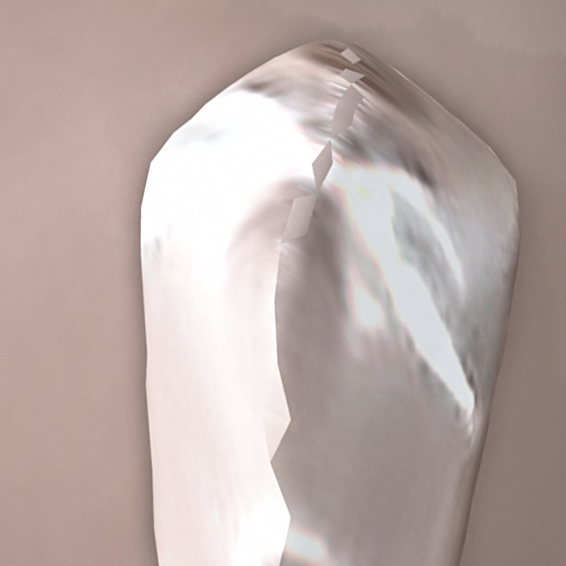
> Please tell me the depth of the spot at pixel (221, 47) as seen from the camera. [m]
0.171
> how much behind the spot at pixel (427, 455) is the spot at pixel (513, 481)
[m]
0.058
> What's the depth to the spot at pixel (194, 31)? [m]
0.168
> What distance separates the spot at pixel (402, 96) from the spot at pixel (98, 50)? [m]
0.066
